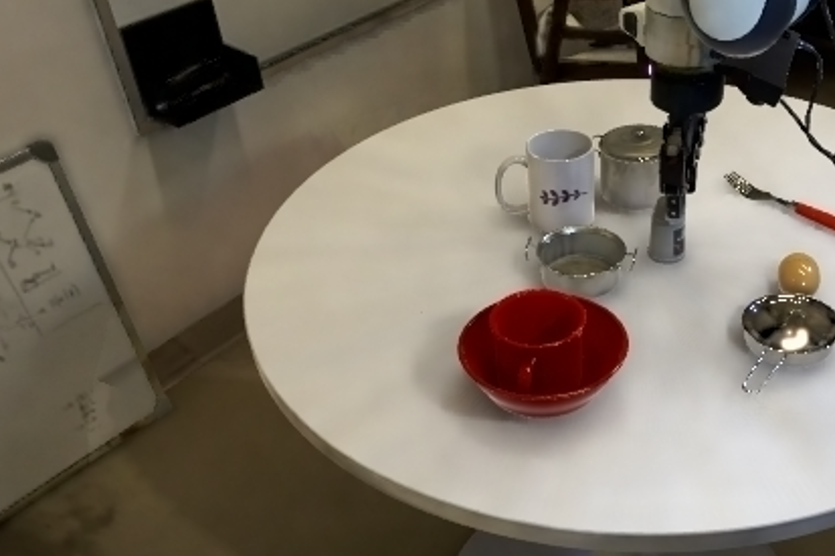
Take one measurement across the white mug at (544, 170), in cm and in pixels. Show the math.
Actual span ≈ 12.0 cm
Edge pixels: (544, 131), (544, 232)
Span in pixels = 232 - 131 = 101 px
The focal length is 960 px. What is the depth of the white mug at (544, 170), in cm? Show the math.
Depth = focal length × actual span / span in pixels = 960 × 12.0 / 101 = 114.1 cm
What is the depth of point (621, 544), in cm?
82.6
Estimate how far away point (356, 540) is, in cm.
177.9
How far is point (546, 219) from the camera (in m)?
1.153
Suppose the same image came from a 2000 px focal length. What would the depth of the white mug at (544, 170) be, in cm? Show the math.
Depth = focal length × actual span / span in pixels = 2000 × 12.0 / 101 = 237.6 cm
